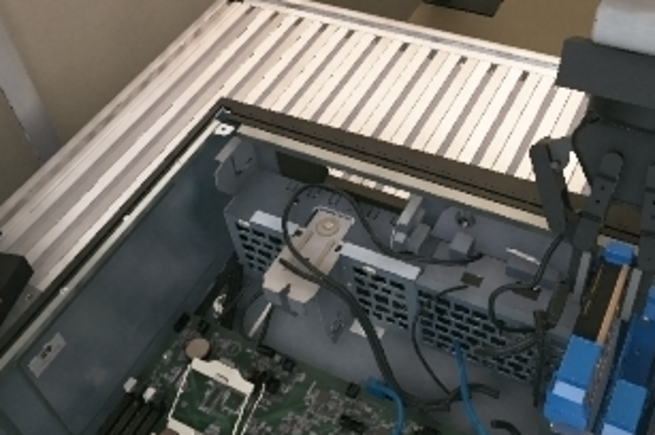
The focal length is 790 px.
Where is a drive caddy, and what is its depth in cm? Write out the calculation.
Pixel: (596, 346)
Endpoints: (564, 423), (631, 247)
Size in the image = √((631 - 564)² + (423 - 247)²) = 188 px
Actual size ≈ 11.7 cm
Distance = focal length · actual size / size in the image = 790 · 11.7 / 188 = 49.2 cm
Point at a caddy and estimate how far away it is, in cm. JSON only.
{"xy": [645, 340], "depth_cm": 56.5}
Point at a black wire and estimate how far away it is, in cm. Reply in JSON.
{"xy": [476, 350], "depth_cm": 47.3}
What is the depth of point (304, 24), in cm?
107.7
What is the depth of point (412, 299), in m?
0.651
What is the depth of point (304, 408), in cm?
65.3
